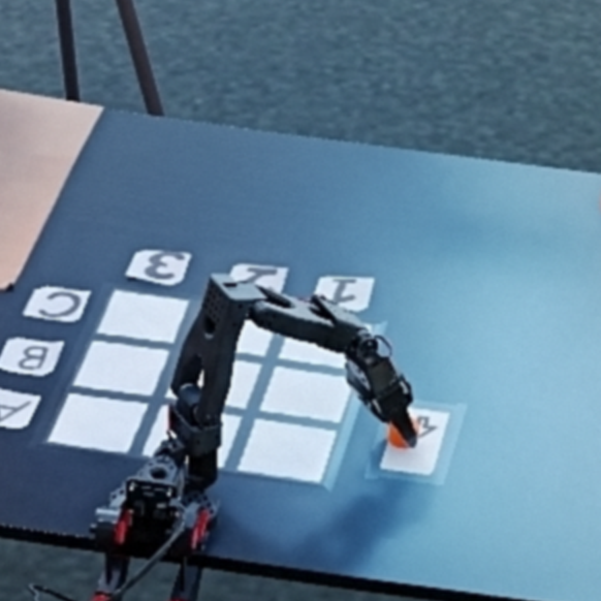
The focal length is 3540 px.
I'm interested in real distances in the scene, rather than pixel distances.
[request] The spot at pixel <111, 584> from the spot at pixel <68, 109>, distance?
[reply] ~0.85 metres
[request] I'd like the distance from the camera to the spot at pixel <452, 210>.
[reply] The camera is 4.02 metres from the spot at pixel <452, 210>.
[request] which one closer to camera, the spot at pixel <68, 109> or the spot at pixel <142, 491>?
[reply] The spot at pixel <142, 491> is closer to the camera.
